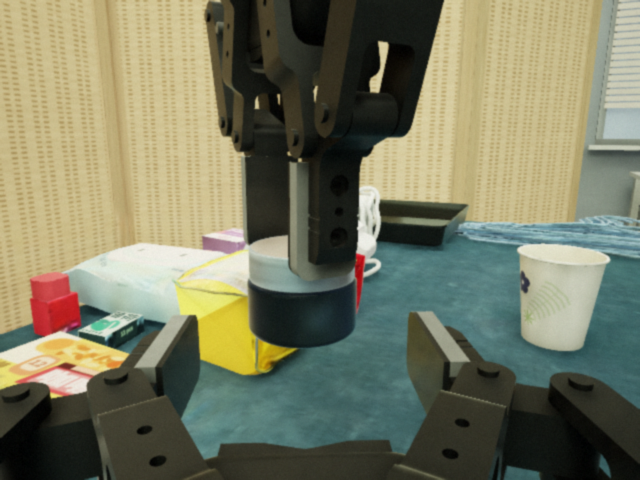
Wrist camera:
From this vantage point, how far off is the paper cup at pixel (566,308) (metres)?
Answer: 0.41 meters
Is the camera closer to the surface at (504,121) than to the small red bottle at pixel (47,309)? Write 1 for yes and 0 for no.
Answer: 0
Quick one: depth of the short cylinder at pixel (317,316) (metres)?
Answer: 0.16 meters
Could you estimate how far the black tray at pixel (393,229) is from the camera (metres)?
Answer: 0.81 meters
Can you tell me which is farther away, the surface at (379,365) or the surface at (568,89)?
Answer: The surface at (568,89)
Report the depth value at the surface at (236,212). Give it in metres.
Answer: 1.43 meters
Find the depth of the surface at (518,117). Give it in metres.
Answer: 1.40 meters
